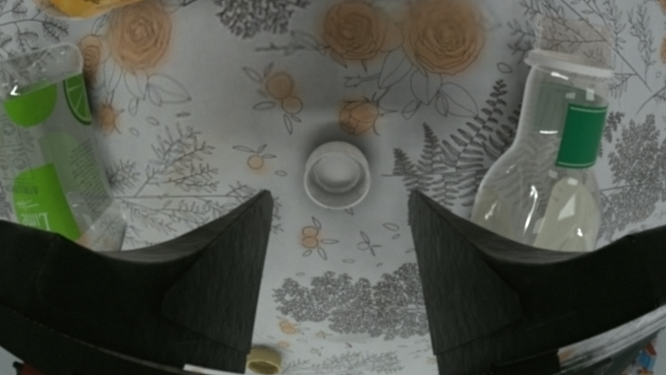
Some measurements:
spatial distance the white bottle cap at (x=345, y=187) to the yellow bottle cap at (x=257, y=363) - 8 inches
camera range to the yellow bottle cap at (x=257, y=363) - 10 inches
